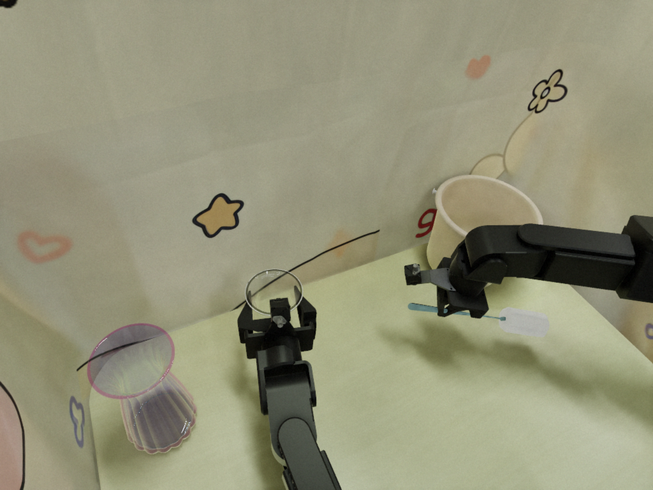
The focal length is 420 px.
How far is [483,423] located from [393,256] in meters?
0.394

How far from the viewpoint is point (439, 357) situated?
806 millimetres

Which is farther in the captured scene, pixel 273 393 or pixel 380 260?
pixel 380 260

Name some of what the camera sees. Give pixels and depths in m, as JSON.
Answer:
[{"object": "translucent purple vase", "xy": [138, 372], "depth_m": 0.612}, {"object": "sponge cup brush", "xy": [539, 321], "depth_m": 0.742}]

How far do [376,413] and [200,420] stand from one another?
11.72 inches

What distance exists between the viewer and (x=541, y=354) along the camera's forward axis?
0.831 metres

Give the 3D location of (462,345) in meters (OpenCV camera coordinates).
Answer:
(0.270, 0.200, 0.829)

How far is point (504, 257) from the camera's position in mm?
601

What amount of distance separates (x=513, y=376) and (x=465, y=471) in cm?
21.1

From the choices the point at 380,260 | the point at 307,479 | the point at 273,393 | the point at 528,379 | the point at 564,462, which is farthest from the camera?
the point at 380,260

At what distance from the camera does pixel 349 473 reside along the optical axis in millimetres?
656

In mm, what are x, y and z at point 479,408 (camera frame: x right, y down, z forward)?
(275, 293, 746)

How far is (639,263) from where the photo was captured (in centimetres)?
55.9

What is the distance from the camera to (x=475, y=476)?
0.669 m

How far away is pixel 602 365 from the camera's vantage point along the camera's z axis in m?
0.827

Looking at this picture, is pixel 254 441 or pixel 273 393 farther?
pixel 254 441

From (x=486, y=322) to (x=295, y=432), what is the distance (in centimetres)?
52.3

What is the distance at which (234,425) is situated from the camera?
688 mm
